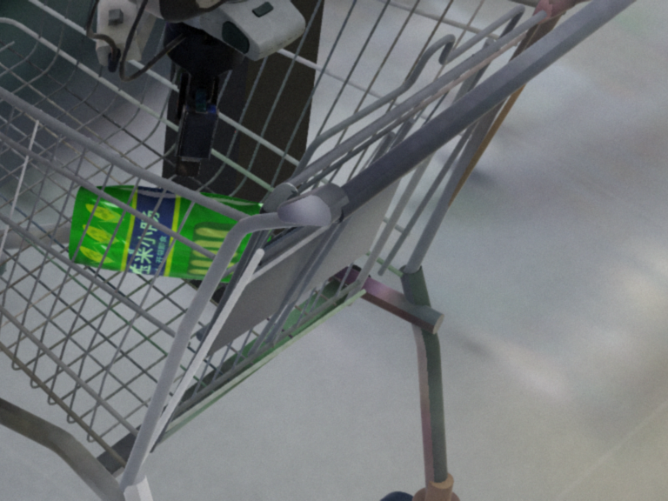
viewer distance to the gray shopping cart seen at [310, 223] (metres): 2.55
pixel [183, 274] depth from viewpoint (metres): 3.15
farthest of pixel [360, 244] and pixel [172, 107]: pixel [172, 107]
